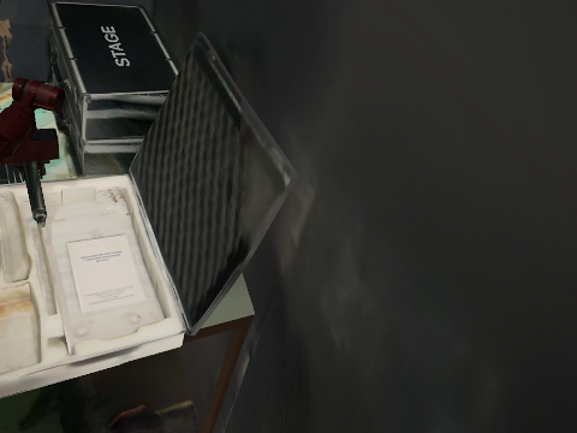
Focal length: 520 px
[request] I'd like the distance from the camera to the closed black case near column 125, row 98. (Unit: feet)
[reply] It's 4.9 ft away.
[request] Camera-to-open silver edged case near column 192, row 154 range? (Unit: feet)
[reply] About 4.3 ft.
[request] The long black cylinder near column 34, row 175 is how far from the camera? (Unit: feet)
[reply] It's about 4.6 ft away.
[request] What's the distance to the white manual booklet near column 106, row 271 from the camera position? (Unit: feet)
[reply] Estimated at 4.5 ft.
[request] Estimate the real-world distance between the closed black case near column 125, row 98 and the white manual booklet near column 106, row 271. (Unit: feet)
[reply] Somewhere around 1.6 ft.
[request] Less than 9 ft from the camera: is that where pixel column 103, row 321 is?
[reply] yep
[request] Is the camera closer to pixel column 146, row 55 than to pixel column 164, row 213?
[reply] nope
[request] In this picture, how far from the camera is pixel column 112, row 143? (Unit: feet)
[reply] Estimated at 5.1 ft.
